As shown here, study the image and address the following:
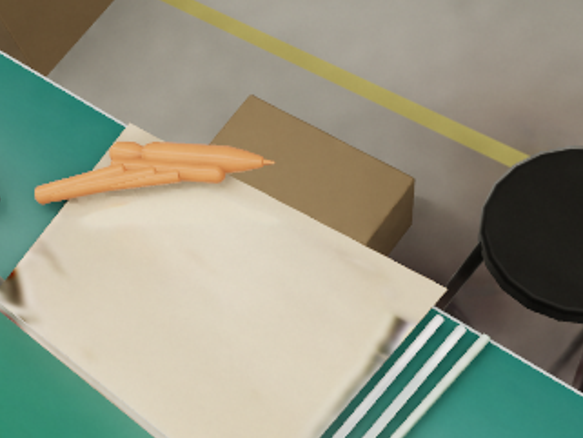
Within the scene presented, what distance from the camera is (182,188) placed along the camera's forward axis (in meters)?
1.112

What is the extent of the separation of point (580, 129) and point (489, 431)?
4.032ft

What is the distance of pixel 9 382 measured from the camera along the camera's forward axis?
100.4 centimetres

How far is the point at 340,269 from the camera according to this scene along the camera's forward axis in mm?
1030

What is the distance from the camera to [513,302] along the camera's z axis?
5.919ft

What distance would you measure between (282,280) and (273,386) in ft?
0.469

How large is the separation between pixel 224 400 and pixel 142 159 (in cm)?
37.1

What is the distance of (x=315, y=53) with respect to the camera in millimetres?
2178

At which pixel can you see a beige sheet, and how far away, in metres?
[249,275], 1.038 metres

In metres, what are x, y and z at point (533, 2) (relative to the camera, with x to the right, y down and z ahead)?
(0.597, -0.542, 2.168)

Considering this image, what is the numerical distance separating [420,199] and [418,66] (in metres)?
0.385

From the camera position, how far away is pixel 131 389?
0.975 metres

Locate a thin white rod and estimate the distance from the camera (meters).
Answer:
(476, 348), 0.960 meters

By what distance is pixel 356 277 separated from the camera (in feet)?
3.356

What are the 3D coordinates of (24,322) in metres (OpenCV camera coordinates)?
(-0.372, 0.144, 1.038)

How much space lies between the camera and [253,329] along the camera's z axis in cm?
100.0
